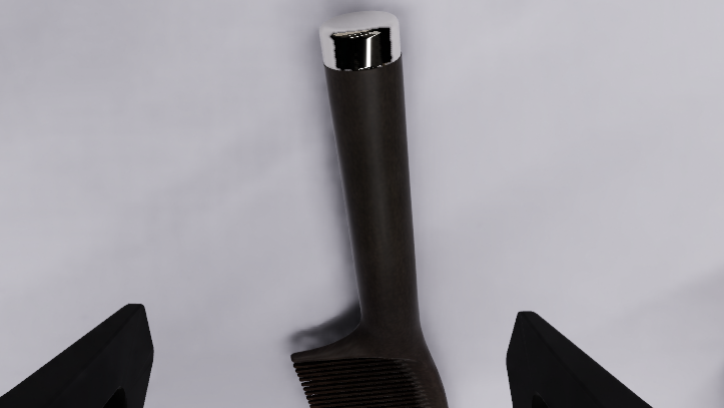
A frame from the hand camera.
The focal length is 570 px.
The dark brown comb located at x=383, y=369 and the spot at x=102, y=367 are 12.8 centimeters apart.
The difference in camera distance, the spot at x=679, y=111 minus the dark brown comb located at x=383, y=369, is -3.0 centimeters.
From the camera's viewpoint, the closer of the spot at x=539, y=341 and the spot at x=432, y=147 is the spot at x=539, y=341.
